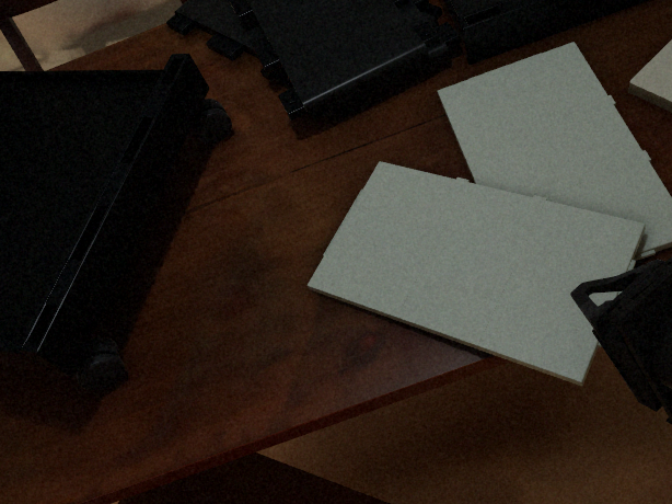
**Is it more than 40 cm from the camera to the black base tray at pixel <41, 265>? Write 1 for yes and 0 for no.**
1

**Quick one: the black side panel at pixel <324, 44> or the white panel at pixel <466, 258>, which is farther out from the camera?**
the black side panel

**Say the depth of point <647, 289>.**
46.2 cm

